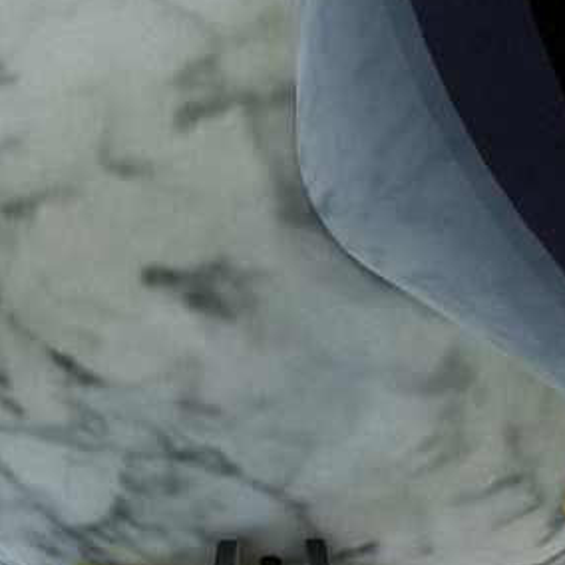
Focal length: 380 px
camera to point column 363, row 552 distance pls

110 mm

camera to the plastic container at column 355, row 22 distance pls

17 mm

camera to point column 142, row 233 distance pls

96 mm

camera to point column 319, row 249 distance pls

99 mm

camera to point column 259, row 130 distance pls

95 mm

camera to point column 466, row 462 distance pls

107 mm

